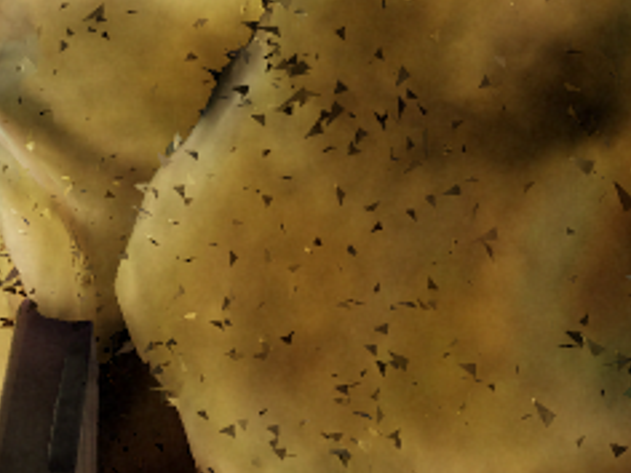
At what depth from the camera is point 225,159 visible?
13.0 centimetres

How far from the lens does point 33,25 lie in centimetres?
15.2

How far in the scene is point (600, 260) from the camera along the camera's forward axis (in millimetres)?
108

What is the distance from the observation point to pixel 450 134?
0.117 meters

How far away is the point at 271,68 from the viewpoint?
0.416 feet

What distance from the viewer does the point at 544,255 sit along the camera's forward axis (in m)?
0.112

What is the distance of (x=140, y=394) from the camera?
6.23 inches

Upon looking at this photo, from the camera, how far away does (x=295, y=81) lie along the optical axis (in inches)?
4.85

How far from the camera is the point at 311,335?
12.3 cm
